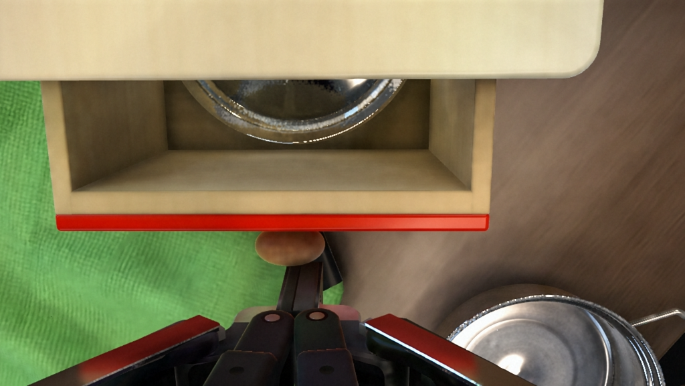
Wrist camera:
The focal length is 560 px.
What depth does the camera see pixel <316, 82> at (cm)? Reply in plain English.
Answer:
Along the camera's viewing axis, pixel <316, 82> is 21.1 cm out.
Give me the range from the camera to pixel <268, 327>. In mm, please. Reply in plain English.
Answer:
Measured from the camera, pixel <268, 327> is 140 mm away.
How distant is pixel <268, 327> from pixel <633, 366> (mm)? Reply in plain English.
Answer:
In the real scene, pixel <633, 366> and pixel <268, 327> are separated by 172 mm, point to point.
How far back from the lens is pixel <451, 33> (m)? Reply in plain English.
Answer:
The z-distance from the camera to pixel <451, 33> is 0.118 m.
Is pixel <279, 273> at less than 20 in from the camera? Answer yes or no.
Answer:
Yes.
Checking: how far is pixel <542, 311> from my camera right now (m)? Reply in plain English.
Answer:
The z-distance from the camera to pixel <542, 311> is 0.246 m.
